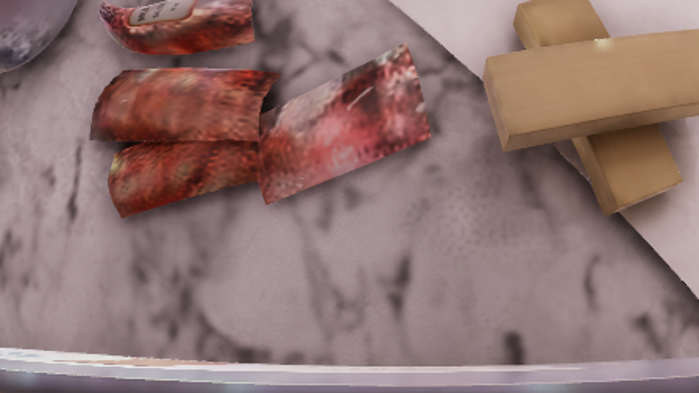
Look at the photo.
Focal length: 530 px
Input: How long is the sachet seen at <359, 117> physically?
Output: 0.058 m
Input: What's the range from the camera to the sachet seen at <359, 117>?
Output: 0.167 m
